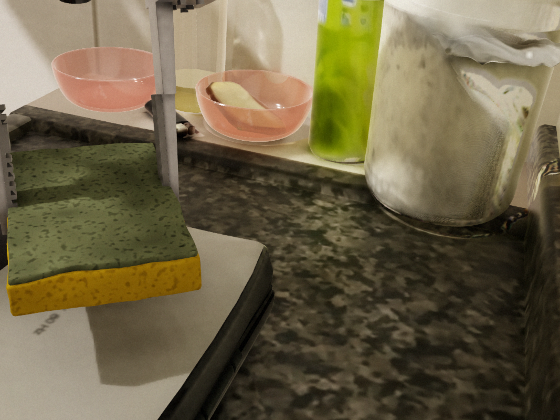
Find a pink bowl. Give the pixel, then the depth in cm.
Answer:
[283,95], 71.8 cm

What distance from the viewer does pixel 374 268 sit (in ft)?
1.632

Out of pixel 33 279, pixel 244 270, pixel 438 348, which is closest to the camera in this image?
pixel 33 279

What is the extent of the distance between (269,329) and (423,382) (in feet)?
0.328

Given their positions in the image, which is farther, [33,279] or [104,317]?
[104,317]

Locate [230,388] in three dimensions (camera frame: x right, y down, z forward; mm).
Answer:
(-28, 101, 379)

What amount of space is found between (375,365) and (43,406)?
0.209 metres

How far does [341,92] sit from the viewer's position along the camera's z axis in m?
0.598

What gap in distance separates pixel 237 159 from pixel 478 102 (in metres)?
0.231

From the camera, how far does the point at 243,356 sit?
1.184ft

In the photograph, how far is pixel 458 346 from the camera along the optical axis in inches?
16.76

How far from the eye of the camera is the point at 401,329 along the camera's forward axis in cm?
43.7

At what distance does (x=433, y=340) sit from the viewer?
429 millimetres

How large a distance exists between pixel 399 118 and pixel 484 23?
9.8cm

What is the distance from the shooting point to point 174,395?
263 mm

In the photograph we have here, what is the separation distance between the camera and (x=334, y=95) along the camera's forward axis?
602mm

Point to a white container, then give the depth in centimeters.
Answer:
(527, 55), 45.8 centimeters

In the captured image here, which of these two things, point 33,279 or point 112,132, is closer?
point 33,279

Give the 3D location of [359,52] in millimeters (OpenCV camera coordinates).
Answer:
(69, -137, 581)
